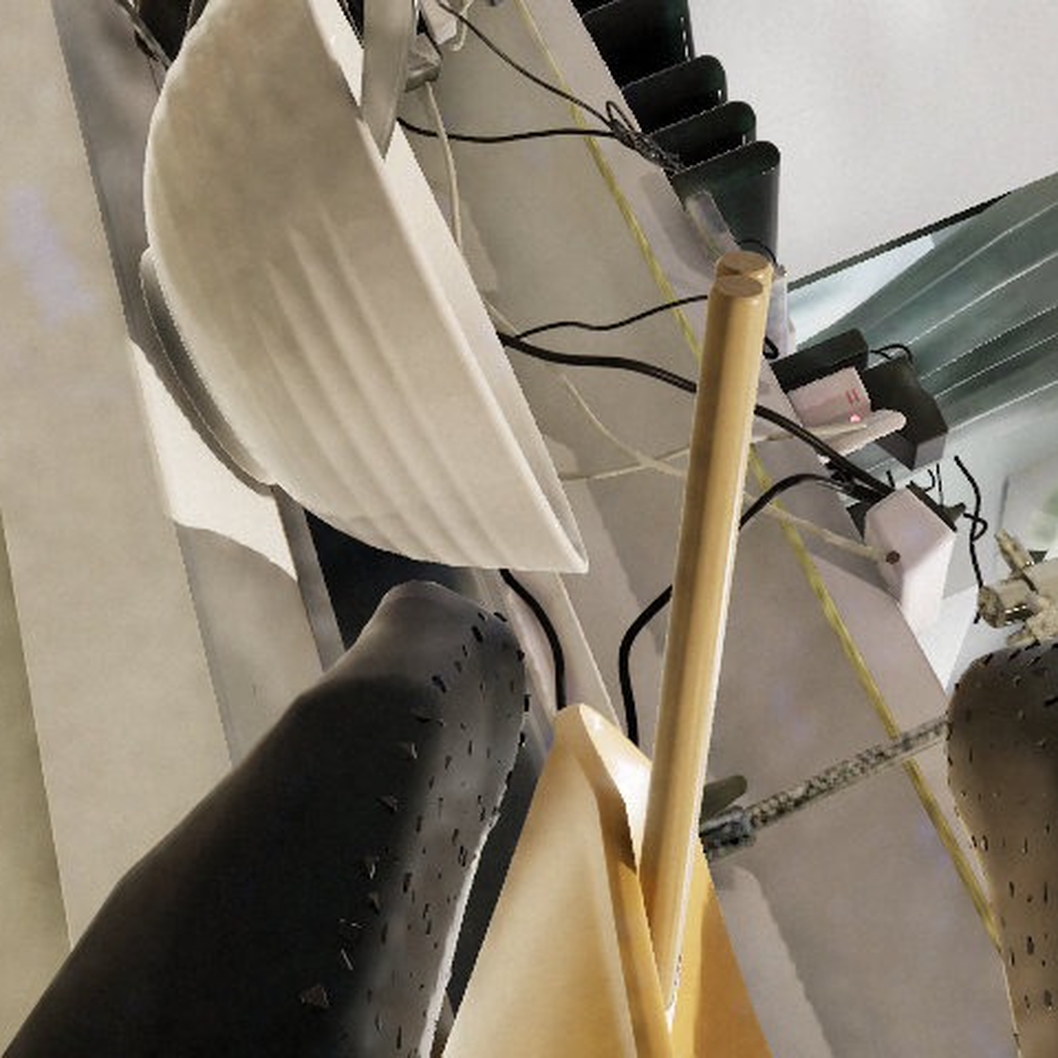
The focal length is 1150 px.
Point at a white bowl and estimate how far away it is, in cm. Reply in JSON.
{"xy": [243, 283], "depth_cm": 22.4}
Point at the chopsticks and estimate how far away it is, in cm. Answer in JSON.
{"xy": [726, 437], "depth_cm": 10.7}
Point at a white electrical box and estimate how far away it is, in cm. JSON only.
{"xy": [909, 530], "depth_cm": 78.1}
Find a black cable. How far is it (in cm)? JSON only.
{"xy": [646, 618], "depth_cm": 73.0}
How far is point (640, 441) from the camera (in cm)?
91.8
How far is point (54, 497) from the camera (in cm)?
23.0
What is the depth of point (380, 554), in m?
0.69
